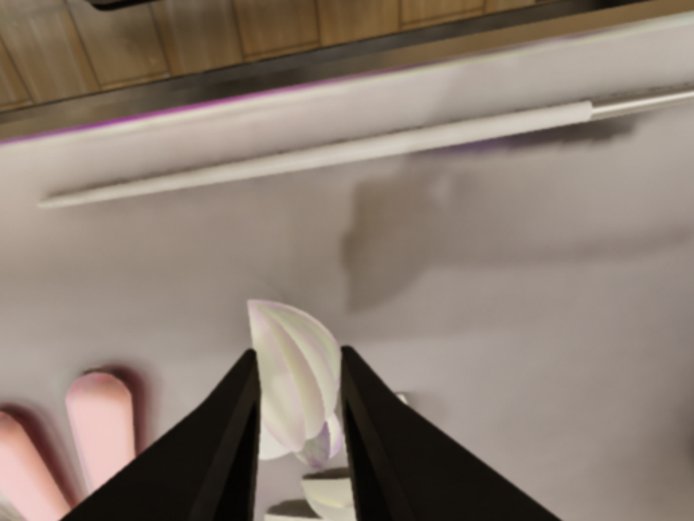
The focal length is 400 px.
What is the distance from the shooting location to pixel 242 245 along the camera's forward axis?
137 mm

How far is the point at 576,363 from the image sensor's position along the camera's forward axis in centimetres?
18.7

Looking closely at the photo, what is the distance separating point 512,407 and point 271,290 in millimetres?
132

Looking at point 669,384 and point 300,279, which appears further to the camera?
point 669,384

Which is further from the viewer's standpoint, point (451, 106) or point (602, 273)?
point (602, 273)

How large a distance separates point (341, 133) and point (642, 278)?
0.12 m

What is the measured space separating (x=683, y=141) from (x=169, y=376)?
0.648ft

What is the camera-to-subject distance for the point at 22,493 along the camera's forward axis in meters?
0.17

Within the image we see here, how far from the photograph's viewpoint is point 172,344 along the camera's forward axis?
0.15 m

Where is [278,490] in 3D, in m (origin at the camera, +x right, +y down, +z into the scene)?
(-0.042, 0.138, 0.221)

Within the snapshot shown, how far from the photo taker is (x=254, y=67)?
2.106 ft

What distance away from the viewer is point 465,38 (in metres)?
0.15

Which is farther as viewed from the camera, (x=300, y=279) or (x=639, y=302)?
(x=639, y=302)

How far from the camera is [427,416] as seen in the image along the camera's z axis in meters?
0.20

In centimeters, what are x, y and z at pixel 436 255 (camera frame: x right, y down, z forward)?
(3.0, 0.0, 14.9)

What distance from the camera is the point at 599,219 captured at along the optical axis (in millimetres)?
150

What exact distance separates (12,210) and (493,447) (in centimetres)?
24.0
